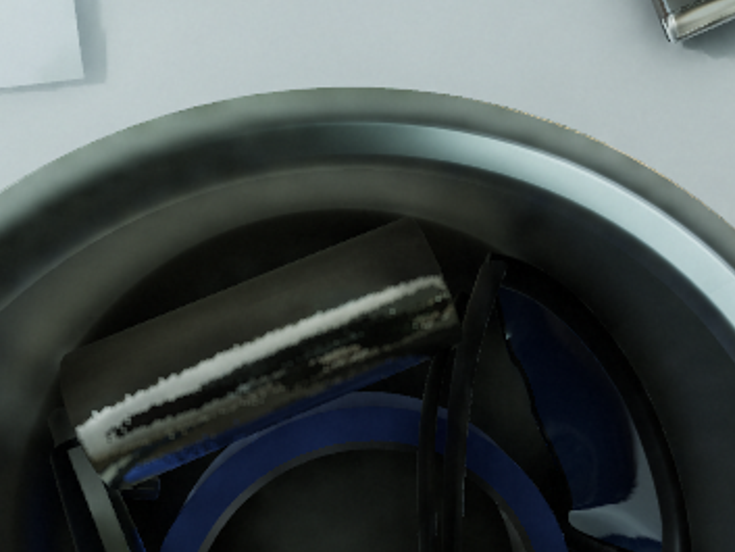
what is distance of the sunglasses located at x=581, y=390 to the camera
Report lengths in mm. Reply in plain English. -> Approximately 223 mm.
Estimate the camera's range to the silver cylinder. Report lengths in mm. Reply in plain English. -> The camera is 193 mm from the silver cylinder.
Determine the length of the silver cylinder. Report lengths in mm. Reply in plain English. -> I'd say 81 mm.
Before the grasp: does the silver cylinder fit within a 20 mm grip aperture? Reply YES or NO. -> NO
